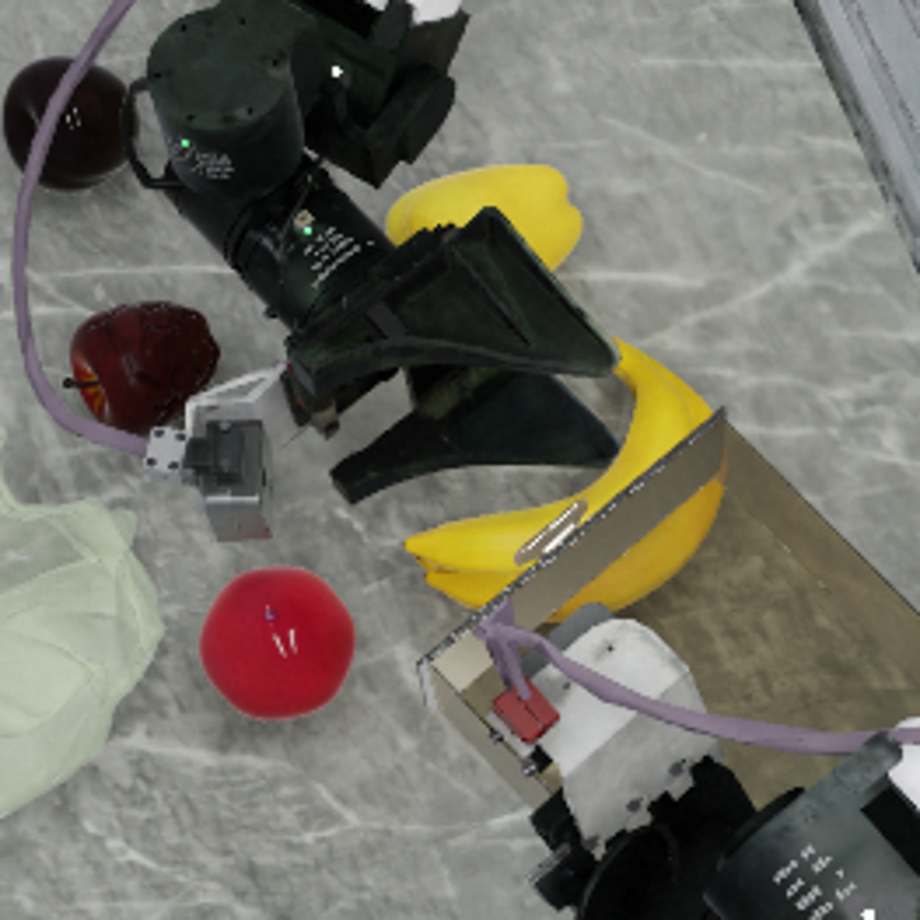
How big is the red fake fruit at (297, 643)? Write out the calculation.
Physical size: about 7.1 cm
Edges: (200, 643), (355, 643)
Size in pixels = 355 - 200 = 155 px
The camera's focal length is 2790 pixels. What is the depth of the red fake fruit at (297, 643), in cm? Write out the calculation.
Distance from the camera = focal length * physical size / size in pixels = 2790 * 7.1 / 155 = 127.8 cm
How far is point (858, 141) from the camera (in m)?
1.495
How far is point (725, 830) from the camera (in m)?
0.980
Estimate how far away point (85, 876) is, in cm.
130.5
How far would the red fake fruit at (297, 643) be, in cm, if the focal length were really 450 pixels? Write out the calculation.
Distance from the camera = focal length * physical size / size in pixels = 450 * 7.1 / 155 = 20.6 cm
